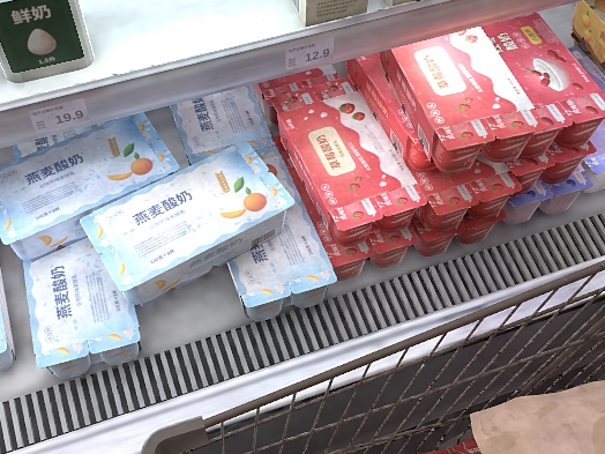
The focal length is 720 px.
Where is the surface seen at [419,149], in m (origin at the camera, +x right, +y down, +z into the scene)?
(0.145, -0.096, 0.902)

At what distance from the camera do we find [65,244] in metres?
0.93

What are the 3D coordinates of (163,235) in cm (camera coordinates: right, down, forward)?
(-17.2, 1.0, 88.0)

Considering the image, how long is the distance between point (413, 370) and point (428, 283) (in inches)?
4.78

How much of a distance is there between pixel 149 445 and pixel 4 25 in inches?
16.16

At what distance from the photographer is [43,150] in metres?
0.95

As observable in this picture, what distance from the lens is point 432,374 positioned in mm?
1019

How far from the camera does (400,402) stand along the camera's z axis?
0.75m

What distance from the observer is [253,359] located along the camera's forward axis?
0.94 meters

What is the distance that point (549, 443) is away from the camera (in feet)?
2.47

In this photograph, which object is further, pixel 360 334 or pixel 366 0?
pixel 360 334

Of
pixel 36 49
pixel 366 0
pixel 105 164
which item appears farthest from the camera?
pixel 105 164

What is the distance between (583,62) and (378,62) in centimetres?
39.2

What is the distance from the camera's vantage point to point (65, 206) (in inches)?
35.51

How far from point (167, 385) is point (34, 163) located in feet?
1.13

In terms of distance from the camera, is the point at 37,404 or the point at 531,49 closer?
the point at 37,404

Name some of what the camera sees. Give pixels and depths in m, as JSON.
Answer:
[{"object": "oat yogurt pack", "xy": [21, 215], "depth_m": 0.892}, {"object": "white milk jug", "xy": [43, 13], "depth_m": 0.669}]

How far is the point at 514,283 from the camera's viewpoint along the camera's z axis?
1.02 metres
